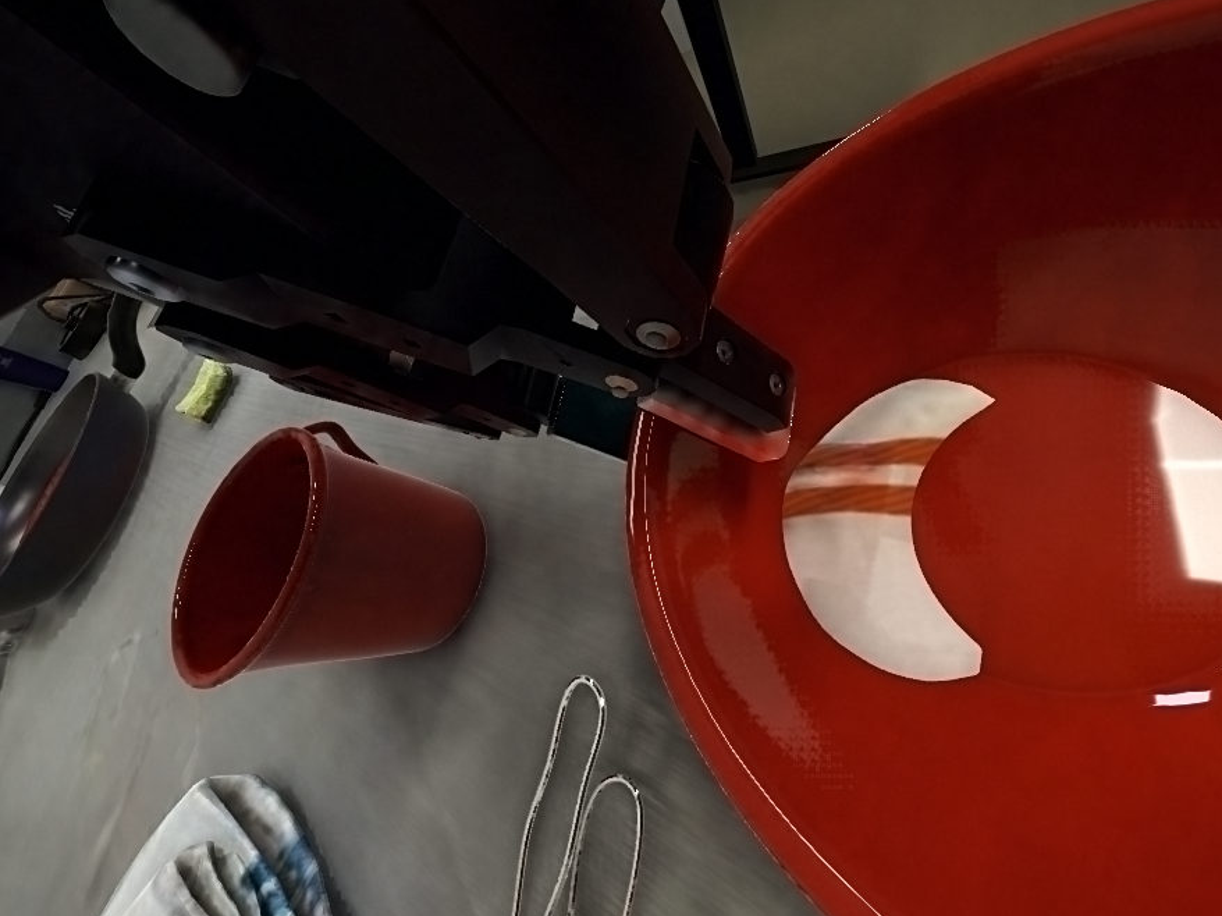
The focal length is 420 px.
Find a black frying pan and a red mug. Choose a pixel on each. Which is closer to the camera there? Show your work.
Black frying pan: at (4, 588), depth: about 42.2 cm
Red mug: at (288, 565), depth: about 19.5 cm
Depths: 19.5 < 42.2
Closer: red mug
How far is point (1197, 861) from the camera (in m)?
0.07
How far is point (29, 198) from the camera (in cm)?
5.2
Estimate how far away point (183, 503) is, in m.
0.41
